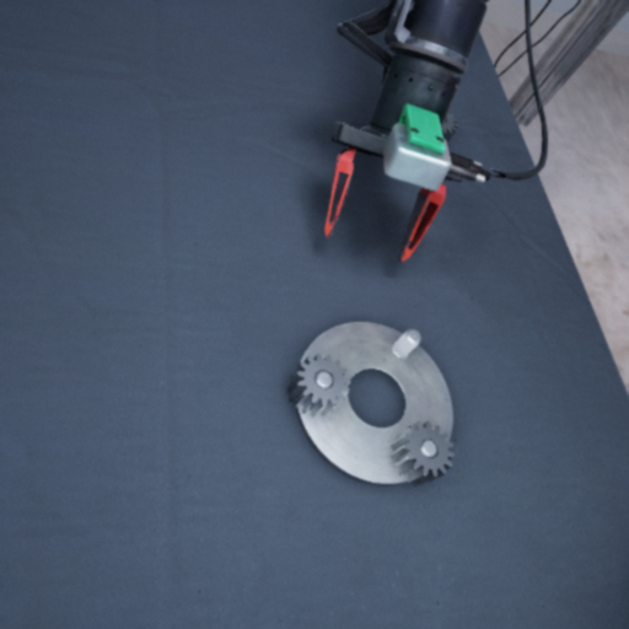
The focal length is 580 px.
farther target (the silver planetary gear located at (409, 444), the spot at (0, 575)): the silver planetary gear located at (409, 444)
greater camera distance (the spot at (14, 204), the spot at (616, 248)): the spot at (616, 248)
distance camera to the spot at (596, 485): 0.50 meters
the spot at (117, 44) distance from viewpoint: 0.57 meters
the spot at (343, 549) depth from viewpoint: 0.40 meters
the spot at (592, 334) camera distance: 0.59 meters
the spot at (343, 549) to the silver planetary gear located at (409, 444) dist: 0.09 meters
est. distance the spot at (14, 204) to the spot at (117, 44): 0.22 meters
